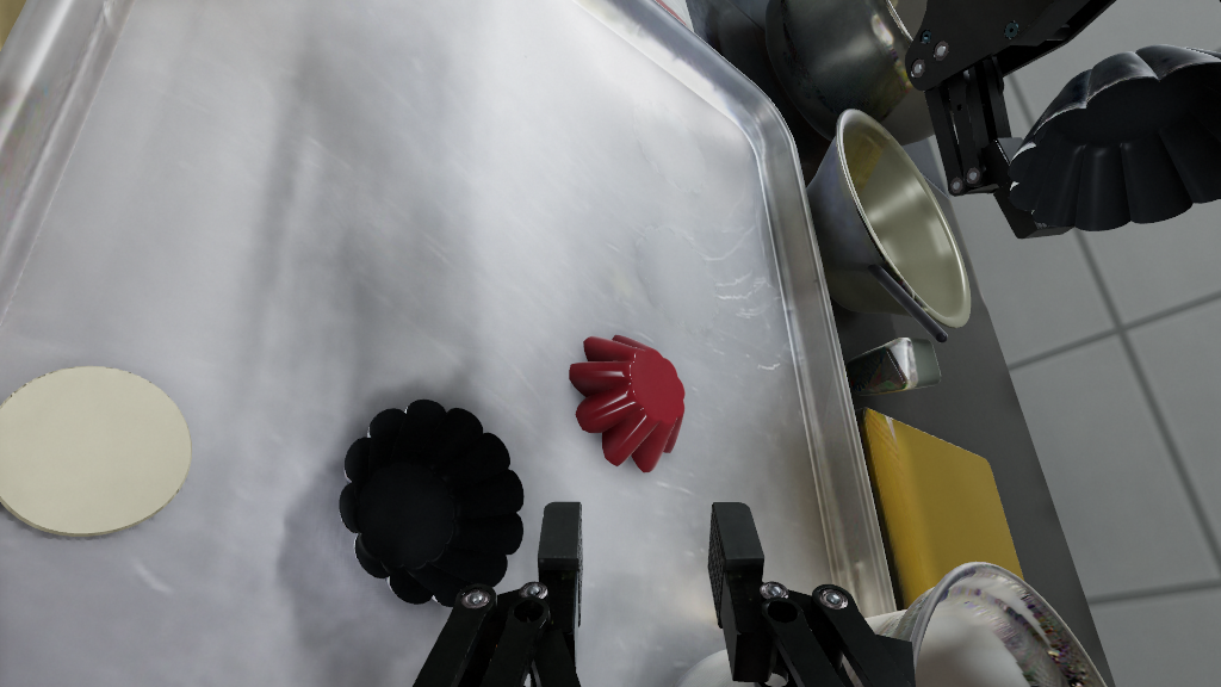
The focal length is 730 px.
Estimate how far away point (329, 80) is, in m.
0.29
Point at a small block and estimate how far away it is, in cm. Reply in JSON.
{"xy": [879, 378], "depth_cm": 48.4}
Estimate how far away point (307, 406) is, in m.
0.23
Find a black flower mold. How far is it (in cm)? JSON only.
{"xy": [1066, 167], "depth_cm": 22.0}
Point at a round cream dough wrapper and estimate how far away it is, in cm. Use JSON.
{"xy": [63, 449], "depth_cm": 18.1}
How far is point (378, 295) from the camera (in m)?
0.27
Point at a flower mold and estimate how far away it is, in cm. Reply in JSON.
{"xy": [642, 406], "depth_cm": 30.9}
